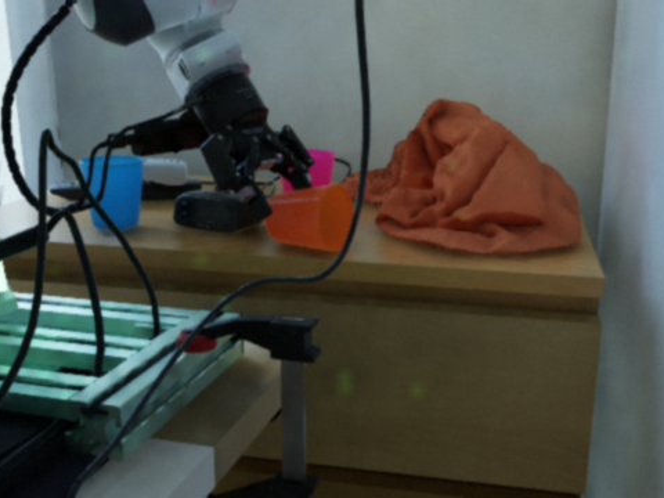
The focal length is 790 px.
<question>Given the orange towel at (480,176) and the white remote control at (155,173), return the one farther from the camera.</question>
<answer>white remote control</answer>
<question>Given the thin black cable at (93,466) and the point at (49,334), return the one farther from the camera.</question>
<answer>point at (49,334)</answer>
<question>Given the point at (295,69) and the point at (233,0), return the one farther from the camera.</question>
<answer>point at (295,69)</answer>
